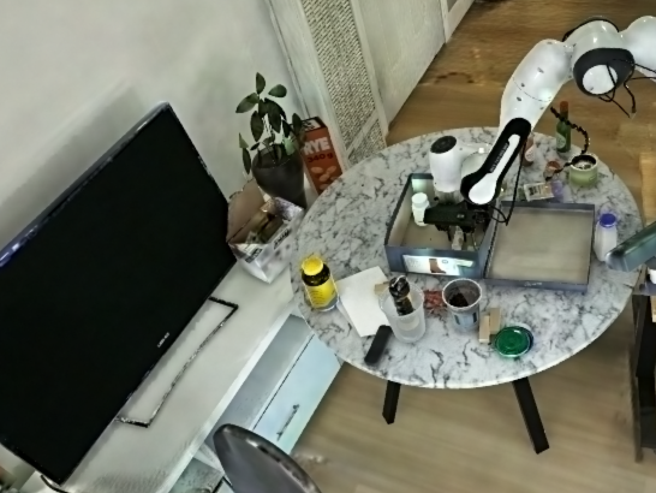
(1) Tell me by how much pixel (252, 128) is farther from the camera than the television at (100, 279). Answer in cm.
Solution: 29
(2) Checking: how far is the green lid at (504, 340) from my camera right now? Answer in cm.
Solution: 161
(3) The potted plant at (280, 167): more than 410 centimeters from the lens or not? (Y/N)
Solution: N
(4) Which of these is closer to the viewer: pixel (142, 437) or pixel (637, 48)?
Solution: pixel (637, 48)
